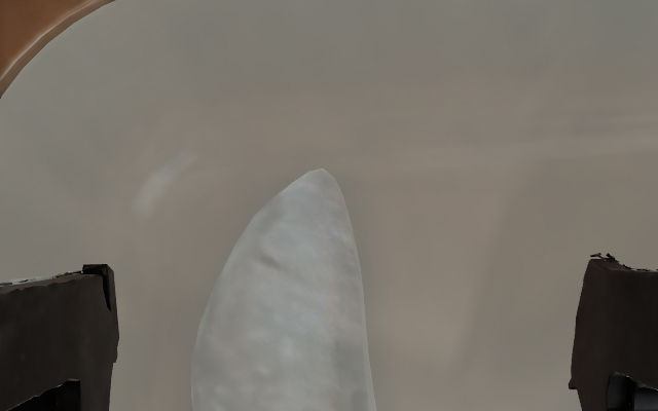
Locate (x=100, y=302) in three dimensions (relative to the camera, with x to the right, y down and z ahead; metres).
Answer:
(-0.023, 0.010, 0.078)

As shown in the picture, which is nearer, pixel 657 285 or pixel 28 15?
pixel 657 285

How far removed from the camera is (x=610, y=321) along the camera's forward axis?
72mm

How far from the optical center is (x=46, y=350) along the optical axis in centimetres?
6.3

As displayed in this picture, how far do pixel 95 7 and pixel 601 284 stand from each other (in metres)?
0.141

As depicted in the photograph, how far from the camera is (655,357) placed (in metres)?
0.062

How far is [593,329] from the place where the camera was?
0.076 metres

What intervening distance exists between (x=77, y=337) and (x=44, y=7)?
126 millimetres

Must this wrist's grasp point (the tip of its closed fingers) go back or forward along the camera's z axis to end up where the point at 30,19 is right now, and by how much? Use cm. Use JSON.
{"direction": "forward", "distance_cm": 9.0}

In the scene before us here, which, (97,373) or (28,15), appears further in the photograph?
(28,15)

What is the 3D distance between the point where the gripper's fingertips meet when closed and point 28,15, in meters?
0.128

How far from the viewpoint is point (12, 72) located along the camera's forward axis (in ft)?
0.561

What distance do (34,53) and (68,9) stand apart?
0.013m

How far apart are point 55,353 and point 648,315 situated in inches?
1.98

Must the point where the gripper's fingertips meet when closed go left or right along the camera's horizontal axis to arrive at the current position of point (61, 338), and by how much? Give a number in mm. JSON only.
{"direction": "left", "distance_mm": 25}

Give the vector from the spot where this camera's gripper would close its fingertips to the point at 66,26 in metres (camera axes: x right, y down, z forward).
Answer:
(-0.062, -0.054, 0.091)

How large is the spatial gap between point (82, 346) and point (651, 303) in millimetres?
51

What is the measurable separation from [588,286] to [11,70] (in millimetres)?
140

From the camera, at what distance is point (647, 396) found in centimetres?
7.1

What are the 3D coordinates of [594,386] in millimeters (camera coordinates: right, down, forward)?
(27, 18, 76)

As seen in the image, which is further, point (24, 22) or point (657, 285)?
point (24, 22)

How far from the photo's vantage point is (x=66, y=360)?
68 mm

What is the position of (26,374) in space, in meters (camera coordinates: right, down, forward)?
(-0.024, 0.013, 0.059)

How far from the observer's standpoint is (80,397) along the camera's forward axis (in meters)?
0.072

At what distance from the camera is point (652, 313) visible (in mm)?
63
